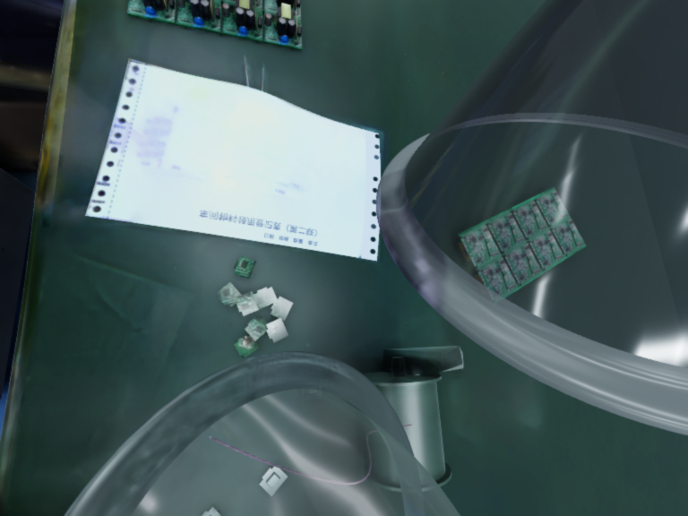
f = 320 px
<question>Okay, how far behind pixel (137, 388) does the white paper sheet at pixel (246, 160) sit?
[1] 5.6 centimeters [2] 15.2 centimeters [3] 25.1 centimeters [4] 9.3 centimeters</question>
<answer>[1]</answer>
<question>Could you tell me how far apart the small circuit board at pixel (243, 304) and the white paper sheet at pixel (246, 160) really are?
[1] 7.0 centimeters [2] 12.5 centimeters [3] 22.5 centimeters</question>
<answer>[2]</answer>
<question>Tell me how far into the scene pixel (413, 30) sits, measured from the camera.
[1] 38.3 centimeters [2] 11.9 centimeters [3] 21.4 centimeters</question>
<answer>[1]</answer>
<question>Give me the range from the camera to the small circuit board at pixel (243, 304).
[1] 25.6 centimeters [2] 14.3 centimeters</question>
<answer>[1]</answer>
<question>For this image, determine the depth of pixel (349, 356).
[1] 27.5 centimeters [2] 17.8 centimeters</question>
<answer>[1]</answer>
